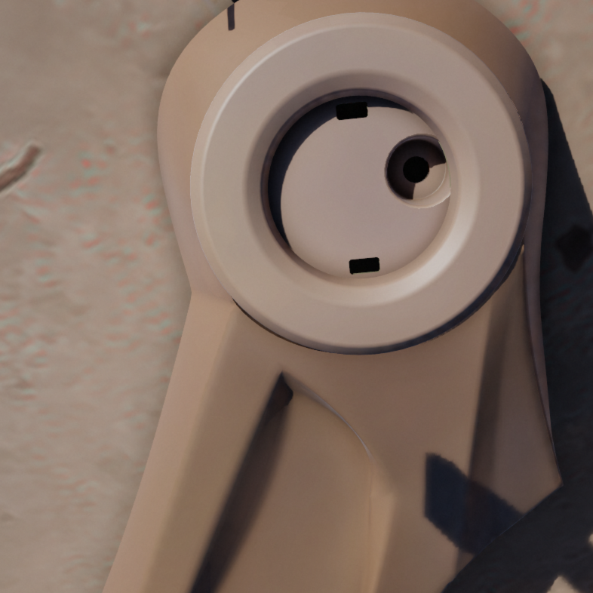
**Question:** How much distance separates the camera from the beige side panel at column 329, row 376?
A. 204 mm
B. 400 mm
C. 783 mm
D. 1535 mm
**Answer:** A.

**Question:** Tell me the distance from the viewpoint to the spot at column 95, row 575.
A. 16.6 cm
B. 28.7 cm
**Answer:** B.

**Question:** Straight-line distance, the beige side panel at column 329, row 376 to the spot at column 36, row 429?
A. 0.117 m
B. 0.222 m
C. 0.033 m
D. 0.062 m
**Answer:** A.

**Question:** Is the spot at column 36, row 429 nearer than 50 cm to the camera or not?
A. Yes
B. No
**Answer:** A.

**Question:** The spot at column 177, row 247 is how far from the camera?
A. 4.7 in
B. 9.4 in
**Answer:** B.

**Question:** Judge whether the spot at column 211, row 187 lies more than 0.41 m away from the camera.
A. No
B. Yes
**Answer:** A.

